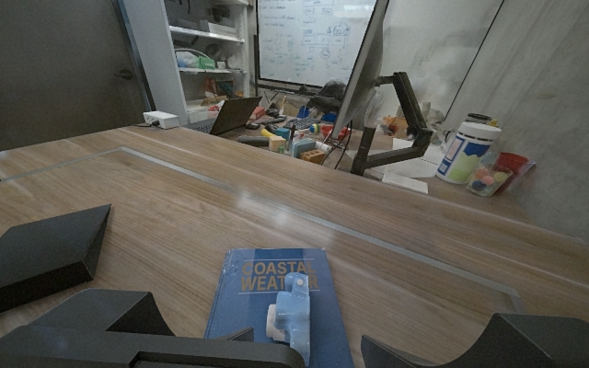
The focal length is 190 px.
closest to end effector among the black rectangular block located at (44, 245) and the spot at (453, 294) = The spot at (453, 294).
the spot at (64, 251) left or right of hand = Left.
the spot at (144, 285) sideways correction = Left: 23.6 cm.
the spot at (144, 285) depth = 27.6 cm.
